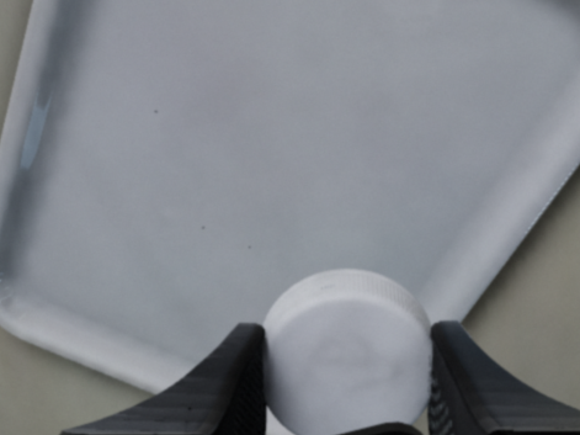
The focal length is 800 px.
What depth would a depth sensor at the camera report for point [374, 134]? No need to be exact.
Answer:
From the viewpoint of this photo, point [374, 134] is 12 in away.
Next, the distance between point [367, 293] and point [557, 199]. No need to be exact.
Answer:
Point [557, 199] lies at a distance from point [367, 293] of about 6 in.
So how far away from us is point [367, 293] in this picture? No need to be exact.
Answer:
Point [367, 293] has a depth from the camera of 7 in.
